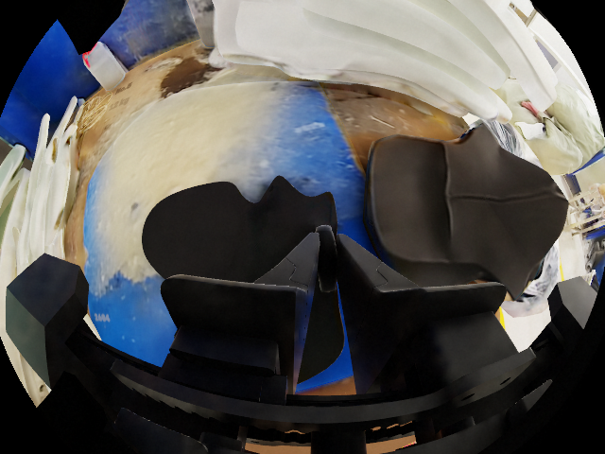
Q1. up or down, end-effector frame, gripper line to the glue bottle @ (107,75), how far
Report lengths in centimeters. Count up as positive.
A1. 18.8

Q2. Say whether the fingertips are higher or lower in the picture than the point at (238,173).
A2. lower

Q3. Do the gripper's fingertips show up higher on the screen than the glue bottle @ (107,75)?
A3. no

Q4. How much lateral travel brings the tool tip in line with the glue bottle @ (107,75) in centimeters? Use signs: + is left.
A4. 32.9

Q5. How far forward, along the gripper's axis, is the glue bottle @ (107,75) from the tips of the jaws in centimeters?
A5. 17.2

